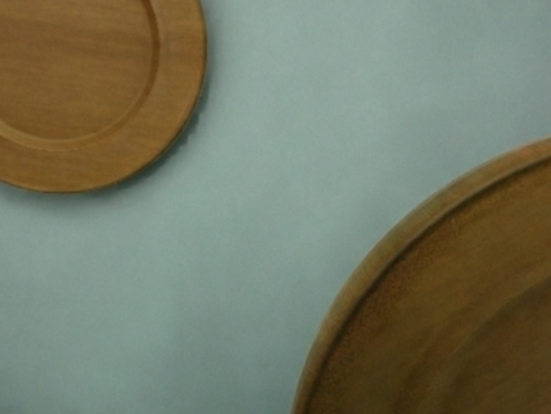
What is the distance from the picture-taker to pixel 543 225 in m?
0.065

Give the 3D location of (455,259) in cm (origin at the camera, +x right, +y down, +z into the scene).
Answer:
(2.0, 0.6, 6.6)

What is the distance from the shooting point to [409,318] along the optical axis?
6.8 cm

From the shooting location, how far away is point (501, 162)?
65 millimetres

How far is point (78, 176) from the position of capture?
181mm

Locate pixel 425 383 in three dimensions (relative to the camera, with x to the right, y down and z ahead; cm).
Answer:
(1.8, 2.0, 6.9)

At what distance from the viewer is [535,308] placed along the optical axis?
6.9 cm

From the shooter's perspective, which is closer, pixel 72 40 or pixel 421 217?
pixel 421 217

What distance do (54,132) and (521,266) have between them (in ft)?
0.498

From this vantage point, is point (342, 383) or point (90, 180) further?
point (90, 180)

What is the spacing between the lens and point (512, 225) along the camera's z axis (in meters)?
0.065

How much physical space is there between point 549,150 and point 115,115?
5.57 inches

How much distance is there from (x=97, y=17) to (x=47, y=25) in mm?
15

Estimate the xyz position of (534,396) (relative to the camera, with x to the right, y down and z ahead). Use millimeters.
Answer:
(32, 23, 72)

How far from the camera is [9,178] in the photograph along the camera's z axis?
0.182 meters

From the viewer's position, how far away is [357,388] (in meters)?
0.070

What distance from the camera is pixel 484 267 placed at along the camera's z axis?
66 mm

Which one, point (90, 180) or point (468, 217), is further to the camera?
point (90, 180)

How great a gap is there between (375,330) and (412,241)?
11mm

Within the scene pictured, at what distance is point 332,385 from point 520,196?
31 millimetres
